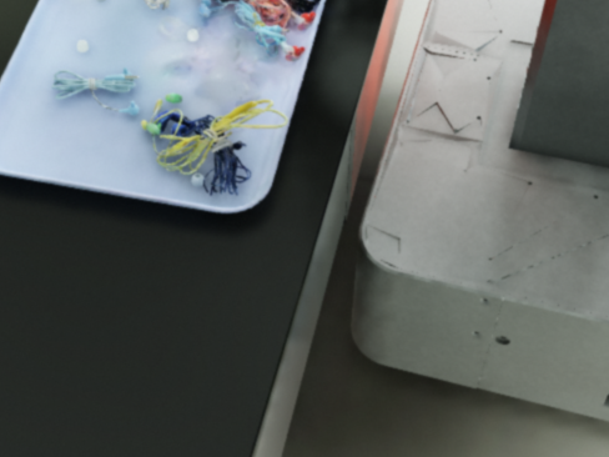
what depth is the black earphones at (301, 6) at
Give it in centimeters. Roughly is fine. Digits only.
103

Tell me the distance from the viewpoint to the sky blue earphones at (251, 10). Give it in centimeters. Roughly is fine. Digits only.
100

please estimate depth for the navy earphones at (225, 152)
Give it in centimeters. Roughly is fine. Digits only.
90

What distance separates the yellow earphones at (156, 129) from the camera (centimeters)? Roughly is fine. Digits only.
93

